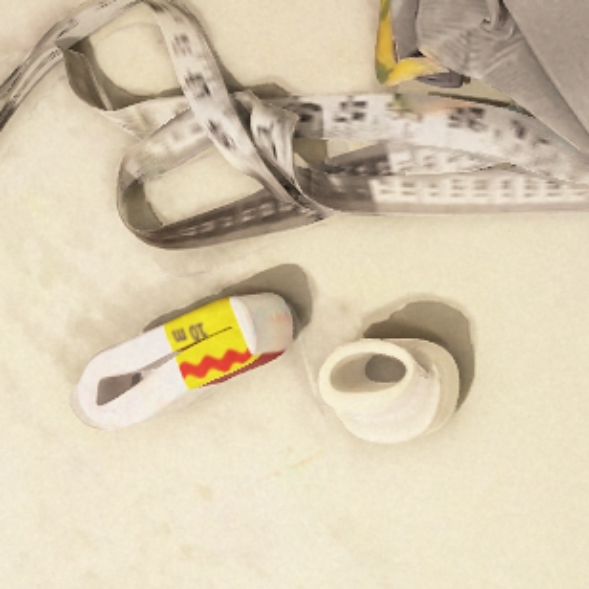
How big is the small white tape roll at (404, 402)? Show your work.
True size ≈ 6.1 cm
Opposite edges: (319, 391), (458, 391)
Size in the image = 458 - 319 = 139 px
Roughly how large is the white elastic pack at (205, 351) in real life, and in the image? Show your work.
True size ≈ 11.0 cm
Opposite edges: (72, 410), (290, 315)
Size in the image = √((290 - 72)² + (410 - 315)²) = 238 px
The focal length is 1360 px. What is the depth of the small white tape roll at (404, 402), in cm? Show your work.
Distance = focal length · true size / size in the image = 1360 · 6.1 / 139 = 59.7 cm
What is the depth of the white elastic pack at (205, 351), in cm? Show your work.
Distance = focal length · true size / size in the image = 1360 · 11.0 / 238 = 62.9 cm
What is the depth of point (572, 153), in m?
0.54
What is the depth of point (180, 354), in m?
0.60
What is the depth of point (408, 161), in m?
0.58
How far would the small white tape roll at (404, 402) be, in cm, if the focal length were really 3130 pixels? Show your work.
Distance = focal length · true size / size in the image = 3130 · 6.1 / 139 = 137.4 cm
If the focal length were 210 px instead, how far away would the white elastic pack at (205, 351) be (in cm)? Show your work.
Distance = focal length · true size / size in the image = 210 · 11.0 / 238 = 9.7 cm
